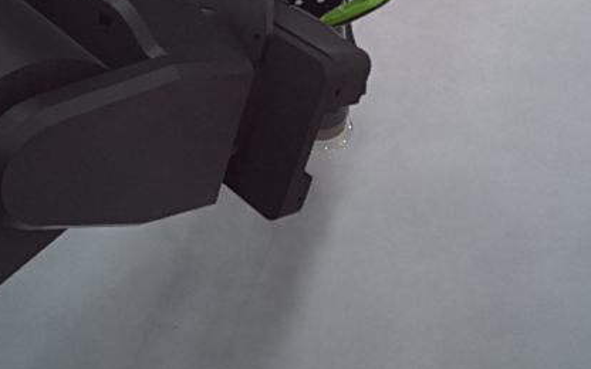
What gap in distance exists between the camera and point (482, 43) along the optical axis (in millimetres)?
634

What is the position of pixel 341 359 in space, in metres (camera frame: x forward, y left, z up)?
(0.447, -0.031, -0.118)

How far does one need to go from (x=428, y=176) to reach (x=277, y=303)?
0.163 metres

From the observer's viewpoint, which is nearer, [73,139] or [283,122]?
[73,139]

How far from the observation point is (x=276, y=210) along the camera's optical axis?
24.3 centimetres

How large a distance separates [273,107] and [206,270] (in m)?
0.289

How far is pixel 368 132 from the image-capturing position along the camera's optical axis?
57.4 centimetres

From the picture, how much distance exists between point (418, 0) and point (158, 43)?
21.28 inches

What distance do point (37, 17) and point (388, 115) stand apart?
1.393 feet

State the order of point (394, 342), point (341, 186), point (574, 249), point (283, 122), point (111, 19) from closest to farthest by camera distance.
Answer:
point (111, 19) → point (283, 122) → point (394, 342) → point (574, 249) → point (341, 186)

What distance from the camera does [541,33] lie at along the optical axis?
636 mm

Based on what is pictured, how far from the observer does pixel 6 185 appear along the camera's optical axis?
166 mm

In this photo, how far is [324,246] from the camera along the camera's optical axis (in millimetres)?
505

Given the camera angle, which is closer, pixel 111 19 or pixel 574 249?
pixel 111 19

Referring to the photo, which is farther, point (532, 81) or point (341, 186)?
point (532, 81)

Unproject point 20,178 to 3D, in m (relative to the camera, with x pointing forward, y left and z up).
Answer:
(0.168, 0.068, 0.002)

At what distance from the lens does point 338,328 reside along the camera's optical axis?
1.513 feet

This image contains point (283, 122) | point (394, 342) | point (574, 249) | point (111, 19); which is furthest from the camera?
point (574, 249)

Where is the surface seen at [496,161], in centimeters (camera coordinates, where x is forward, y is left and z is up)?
(54.0, -16.7, 1.9)

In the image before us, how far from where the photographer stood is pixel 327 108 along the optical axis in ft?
0.740

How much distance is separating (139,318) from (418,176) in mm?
241

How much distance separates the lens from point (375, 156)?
0.556m
